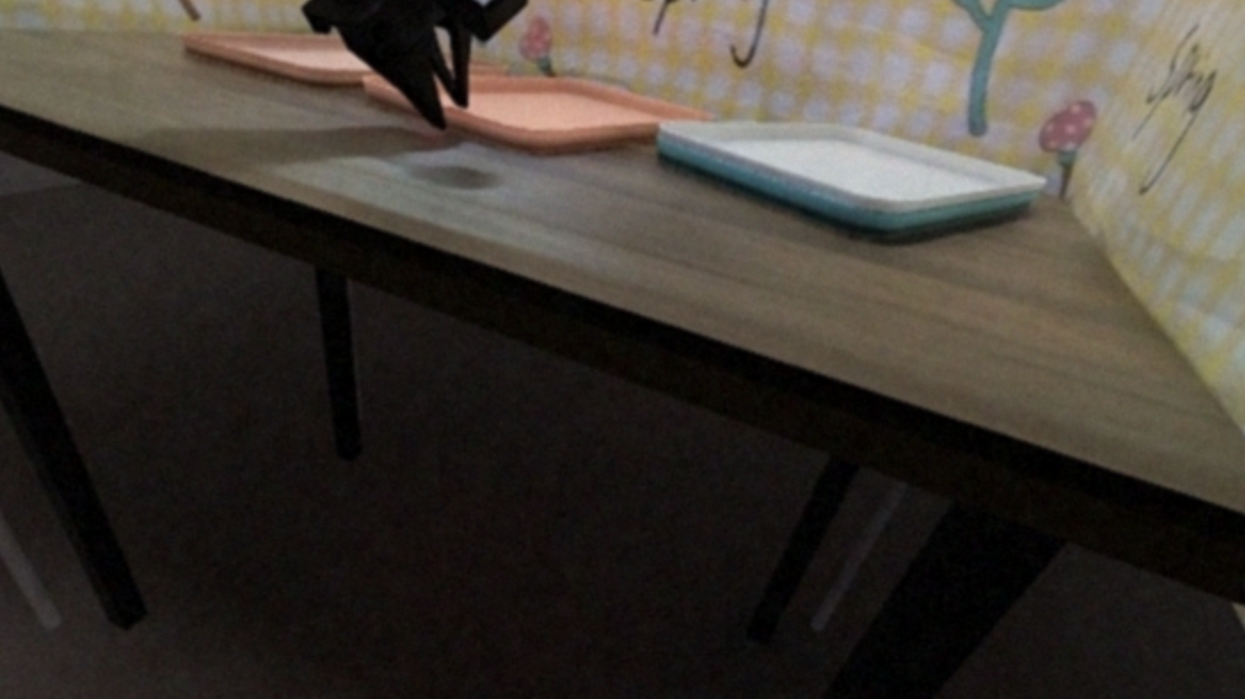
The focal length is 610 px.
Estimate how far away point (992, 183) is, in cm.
56.5
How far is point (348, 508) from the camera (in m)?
1.147
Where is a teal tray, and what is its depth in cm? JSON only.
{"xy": [702, 165], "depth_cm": 45.8}
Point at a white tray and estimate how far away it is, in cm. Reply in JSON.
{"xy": [850, 154], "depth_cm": 59.5}
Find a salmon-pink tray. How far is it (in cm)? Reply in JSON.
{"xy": [311, 60], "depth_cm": 67.4}
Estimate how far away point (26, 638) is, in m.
0.861
